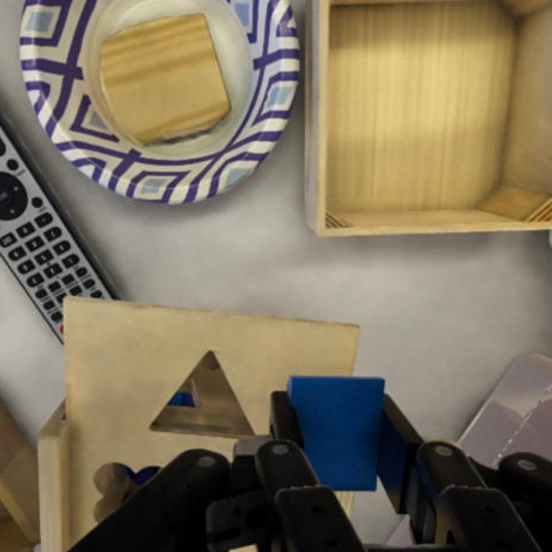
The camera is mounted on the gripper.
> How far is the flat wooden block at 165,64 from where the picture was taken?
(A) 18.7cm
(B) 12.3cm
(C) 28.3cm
C
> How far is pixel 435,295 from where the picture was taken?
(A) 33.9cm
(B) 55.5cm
A
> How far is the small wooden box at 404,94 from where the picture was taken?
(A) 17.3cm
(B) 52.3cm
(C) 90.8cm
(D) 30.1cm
D
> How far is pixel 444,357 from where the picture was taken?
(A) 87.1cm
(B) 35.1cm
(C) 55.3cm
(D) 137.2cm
B
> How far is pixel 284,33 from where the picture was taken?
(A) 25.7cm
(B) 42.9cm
A
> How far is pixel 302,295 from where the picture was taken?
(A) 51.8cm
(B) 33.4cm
B
